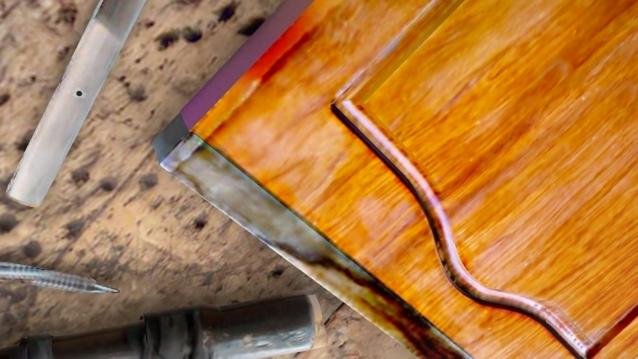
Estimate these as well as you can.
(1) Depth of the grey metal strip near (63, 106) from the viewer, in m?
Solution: I'd say 0.323 m.
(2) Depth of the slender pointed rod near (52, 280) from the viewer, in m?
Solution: I'd say 0.361 m.
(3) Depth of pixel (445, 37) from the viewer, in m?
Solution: I'd say 0.354 m.
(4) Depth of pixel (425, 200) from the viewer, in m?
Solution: I'd say 0.405 m.
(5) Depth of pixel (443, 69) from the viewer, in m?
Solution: I'd say 0.362 m.
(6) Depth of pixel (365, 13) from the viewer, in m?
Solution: I'd say 0.332 m.
